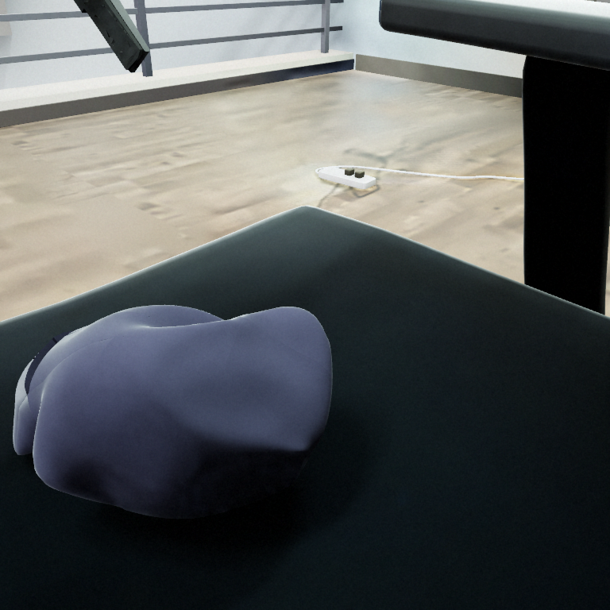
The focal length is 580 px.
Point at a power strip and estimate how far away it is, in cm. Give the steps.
Location: (353, 181)
Endpoints: (321, 170), (375, 183)
Size in the image = √((375 − 321)² + (183 − 170)²) = 56 px
Real size ≈ 21.0 cm
Depth = focal length × real size / size in the image = 580 × 21.0 / 56 = 217.5 cm
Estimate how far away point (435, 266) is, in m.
0.448
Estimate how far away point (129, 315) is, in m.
0.267
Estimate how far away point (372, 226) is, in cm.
50.6
